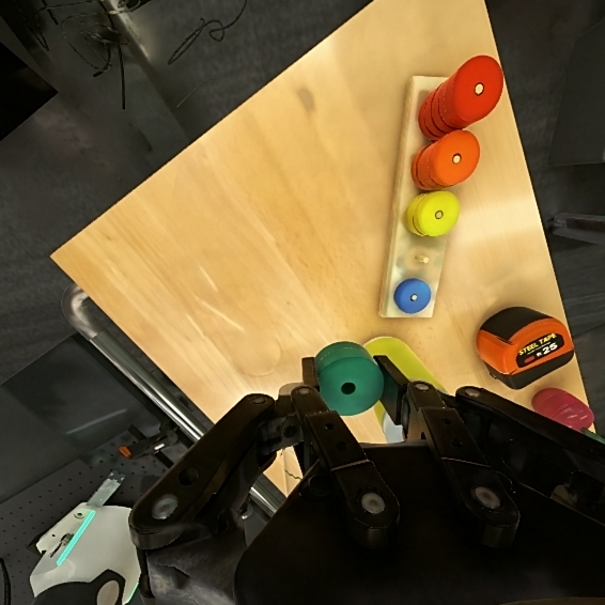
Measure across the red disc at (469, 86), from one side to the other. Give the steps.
Physical size ≈ 3.8 cm
Edges: (454, 71), (492, 109)
Size in pixels = sqrt((492 - 454)^2 + (109 - 71)^2) = 54 px
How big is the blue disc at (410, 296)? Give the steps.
Physical size ≈ 3.7 cm
Edges: (399, 308), (425, 282)
Size in pixels = sqrt((425 - 399)^2 + (308 - 282)^2) = 37 px
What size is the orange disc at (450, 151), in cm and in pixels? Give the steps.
Physical size ≈ 3.7 cm
Edges: (443, 136), (464, 179)
Size in pixels = sqrt((464 - 443)^2 + (179 - 136)^2) = 48 px
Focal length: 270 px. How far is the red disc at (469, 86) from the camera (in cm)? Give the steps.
Distance from the camera = focal length * physical size / size in pixels = 270 * 3.8 / 54 = 19.0 cm
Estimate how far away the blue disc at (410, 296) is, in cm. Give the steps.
Distance from the camera = focal length * physical size / size in pixels = 270 * 3.7 / 37 = 27.0 cm
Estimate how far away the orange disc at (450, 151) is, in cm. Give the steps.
Distance from the camera = focal length * physical size / size in pixels = 270 * 3.7 / 48 = 20.8 cm
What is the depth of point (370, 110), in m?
0.244
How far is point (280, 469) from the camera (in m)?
0.403
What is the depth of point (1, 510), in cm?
51.2
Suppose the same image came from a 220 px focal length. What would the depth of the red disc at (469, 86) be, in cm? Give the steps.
Distance from the camera = focal length * physical size / size in pixels = 220 * 3.8 / 54 = 15.5 cm
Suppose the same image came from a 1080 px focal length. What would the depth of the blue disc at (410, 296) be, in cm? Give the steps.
Distance from the camera = focal length * physical size / size in pixels = 1080 * 3.7 / 37 = 108.0 cm
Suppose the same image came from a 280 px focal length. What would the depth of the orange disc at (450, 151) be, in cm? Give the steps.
Distance from the camera = focal length * physical size / size in pixels = 280 * 3.7 / 48 = 21.6 cm
